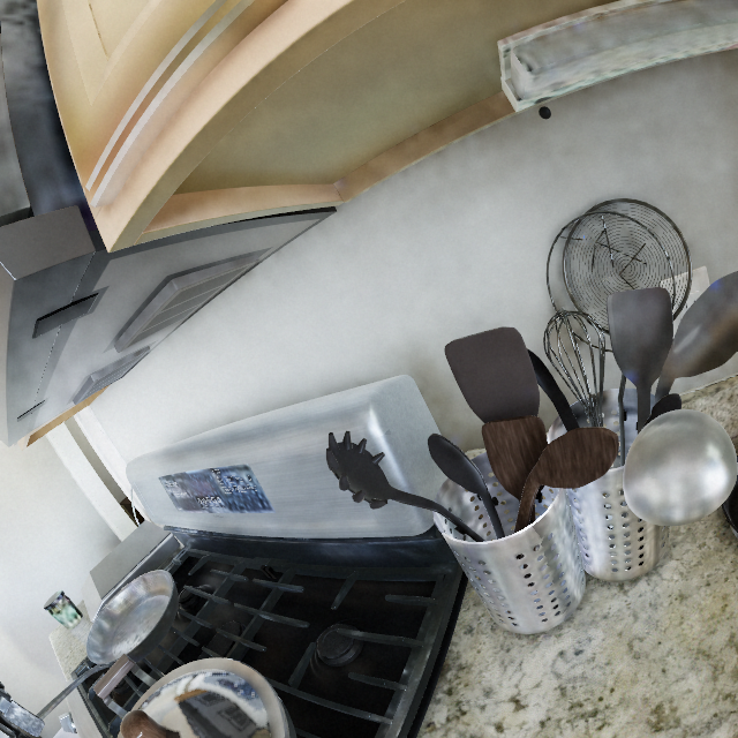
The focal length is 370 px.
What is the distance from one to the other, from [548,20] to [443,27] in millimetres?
90

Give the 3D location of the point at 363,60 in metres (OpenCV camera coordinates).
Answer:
(-0.003, -0.169, 0.151)

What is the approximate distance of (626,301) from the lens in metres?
0.261

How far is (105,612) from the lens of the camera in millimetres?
538

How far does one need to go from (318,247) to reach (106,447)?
119.5 cm

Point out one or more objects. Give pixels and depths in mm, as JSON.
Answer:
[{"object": "grate", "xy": [430, 638], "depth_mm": 330}, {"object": "spatula", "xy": [484, 384], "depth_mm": 306}, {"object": "silver ladle", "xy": [676, 456], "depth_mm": 149}, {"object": "dark utensil", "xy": [352, 457], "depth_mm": 299}, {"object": "pan", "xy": [111, 675], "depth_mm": 273}]

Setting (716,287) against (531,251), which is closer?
(716,287)

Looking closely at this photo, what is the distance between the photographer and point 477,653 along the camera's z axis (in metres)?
0.304

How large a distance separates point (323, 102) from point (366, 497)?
27.6 centimetres

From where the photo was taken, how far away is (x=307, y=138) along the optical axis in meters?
0.231

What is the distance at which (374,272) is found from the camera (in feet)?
1.459

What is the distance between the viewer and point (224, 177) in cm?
22.1

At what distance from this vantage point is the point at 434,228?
0.392m

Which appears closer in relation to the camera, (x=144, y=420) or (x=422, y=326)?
(x=422, y=326)

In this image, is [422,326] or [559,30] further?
[422,326]

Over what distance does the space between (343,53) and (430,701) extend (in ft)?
1.743

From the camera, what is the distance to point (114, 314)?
0.303 meters

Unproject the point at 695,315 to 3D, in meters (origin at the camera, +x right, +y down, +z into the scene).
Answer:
(0.239, -0.039, 0.192)
